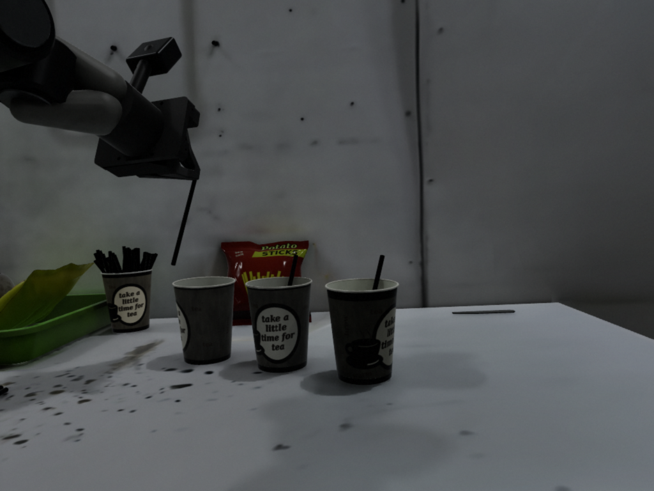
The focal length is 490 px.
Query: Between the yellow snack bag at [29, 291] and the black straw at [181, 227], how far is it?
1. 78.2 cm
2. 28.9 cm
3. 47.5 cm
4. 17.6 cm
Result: 2
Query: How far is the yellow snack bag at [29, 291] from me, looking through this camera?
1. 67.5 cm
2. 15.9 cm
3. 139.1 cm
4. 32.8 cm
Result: 1
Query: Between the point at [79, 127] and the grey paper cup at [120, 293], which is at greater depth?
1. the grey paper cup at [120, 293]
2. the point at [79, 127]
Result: 1
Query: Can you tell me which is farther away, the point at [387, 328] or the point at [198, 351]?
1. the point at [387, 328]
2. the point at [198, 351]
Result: 2
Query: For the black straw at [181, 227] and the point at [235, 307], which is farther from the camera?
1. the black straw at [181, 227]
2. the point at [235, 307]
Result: 2
